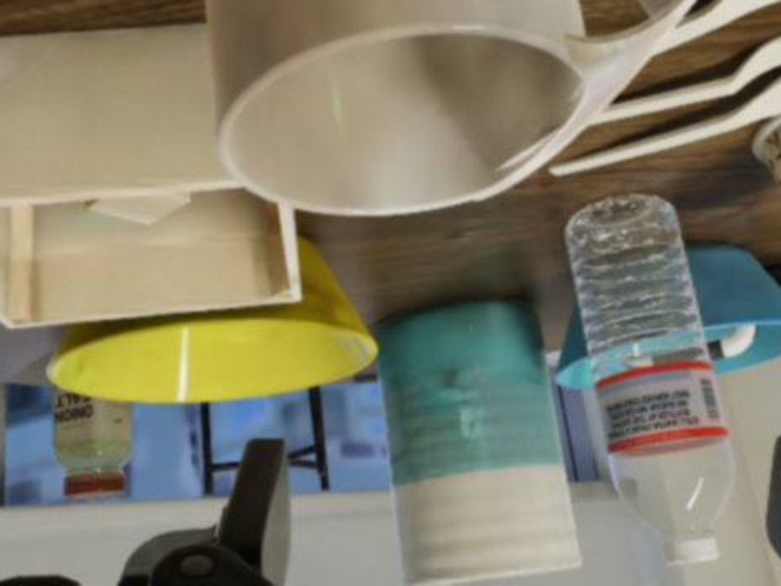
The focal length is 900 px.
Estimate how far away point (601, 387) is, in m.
0.484
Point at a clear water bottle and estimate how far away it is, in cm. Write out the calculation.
Pixel: (634, 283)
Endpoints: (615, 197), (687, 537)
Size in the image = sqrt((687 - 615)^2 + (537 - 197)^2) = 348 px
Real size: about 18.1 cm
Depth = focal length * real size / size in the image = 900 * 18.1 / 348 = 46.8 cm
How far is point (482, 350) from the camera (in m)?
0.636
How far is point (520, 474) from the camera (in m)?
0.613
